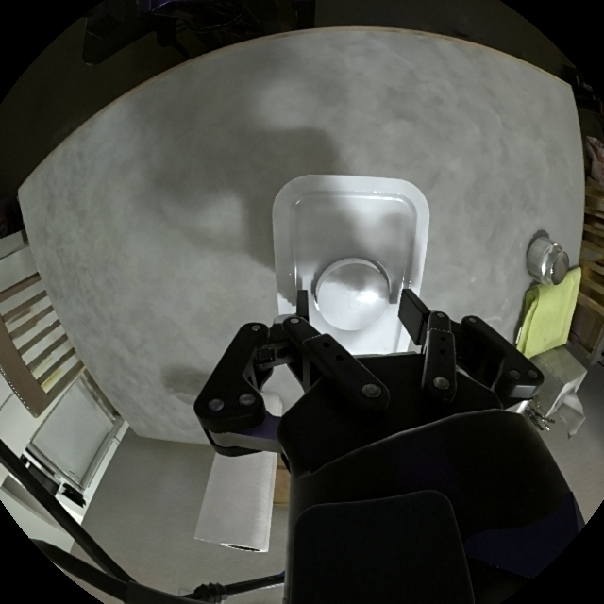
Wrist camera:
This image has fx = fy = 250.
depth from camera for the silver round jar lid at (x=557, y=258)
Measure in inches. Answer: 9.7 inches.
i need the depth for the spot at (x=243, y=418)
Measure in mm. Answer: 71 millimetres.
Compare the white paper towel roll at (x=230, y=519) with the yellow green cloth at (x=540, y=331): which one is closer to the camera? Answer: The white paper towel roll.
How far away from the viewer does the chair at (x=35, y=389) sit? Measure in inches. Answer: 17.7 inches.
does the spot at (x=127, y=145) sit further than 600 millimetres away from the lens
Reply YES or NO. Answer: NO.
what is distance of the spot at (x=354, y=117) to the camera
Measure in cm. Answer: 24.3 centimetres.
